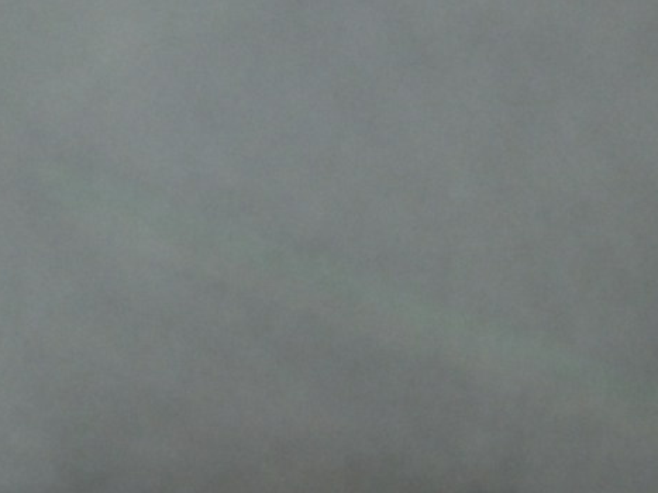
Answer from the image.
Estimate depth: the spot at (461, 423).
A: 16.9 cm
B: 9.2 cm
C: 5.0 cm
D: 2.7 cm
A: 16.9 cm
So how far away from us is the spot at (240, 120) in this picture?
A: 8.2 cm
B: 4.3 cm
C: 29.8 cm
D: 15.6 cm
D: 15.6 cm
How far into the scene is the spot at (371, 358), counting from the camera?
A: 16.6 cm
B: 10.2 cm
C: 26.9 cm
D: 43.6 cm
A: 16.6 cm
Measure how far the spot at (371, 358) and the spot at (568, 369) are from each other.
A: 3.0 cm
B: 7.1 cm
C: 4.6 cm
A: 3.0 cm
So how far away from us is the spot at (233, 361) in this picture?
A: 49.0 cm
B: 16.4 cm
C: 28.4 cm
B: 16.4 cm
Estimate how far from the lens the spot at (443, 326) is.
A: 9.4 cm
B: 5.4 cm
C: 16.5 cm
C: 16.5 cm
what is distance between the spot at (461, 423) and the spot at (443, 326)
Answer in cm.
1.6 cm
